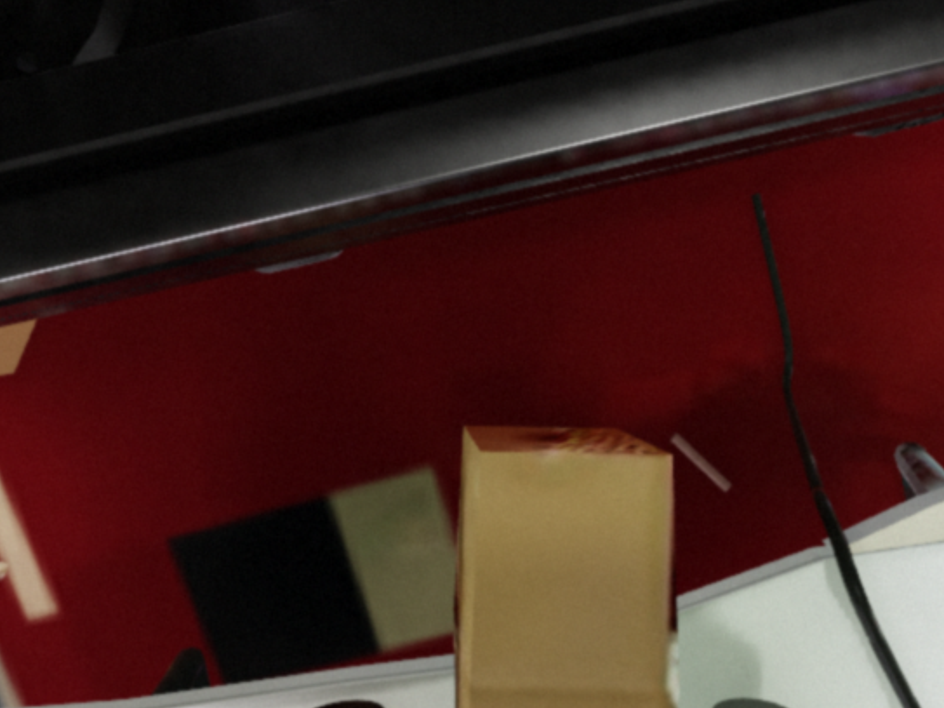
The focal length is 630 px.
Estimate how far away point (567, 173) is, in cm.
15.9
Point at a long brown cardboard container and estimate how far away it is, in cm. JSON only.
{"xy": [600, 630], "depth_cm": 17.0}
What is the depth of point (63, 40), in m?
0.161
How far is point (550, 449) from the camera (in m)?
0.168
